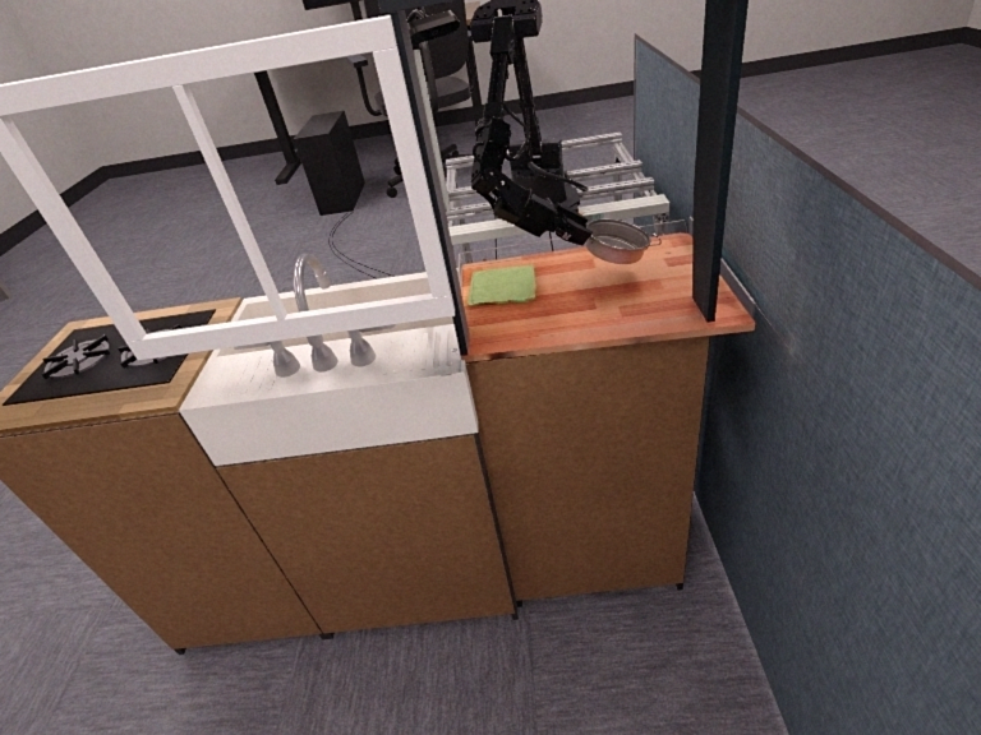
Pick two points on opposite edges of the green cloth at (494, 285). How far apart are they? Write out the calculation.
Actual size ≈ 10.6 cm
Edges: (470, 288), (535, 282)
Size in the image = √((535 - 470)² + (288 - 282)²) = 65 px
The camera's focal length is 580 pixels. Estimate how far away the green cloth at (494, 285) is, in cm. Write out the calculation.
Distance from the camera = focal length · actual size / size in the image = 580 · 10.6 / 65 = 94.6 cm
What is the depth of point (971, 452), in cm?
47.6
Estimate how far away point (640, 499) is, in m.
1.02
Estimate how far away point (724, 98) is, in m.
0.62
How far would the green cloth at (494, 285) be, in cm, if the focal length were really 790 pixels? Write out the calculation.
Distance from the camera = focal length · actual size / size in the image = 790 · 10.6 / 65 = 128.8 cm
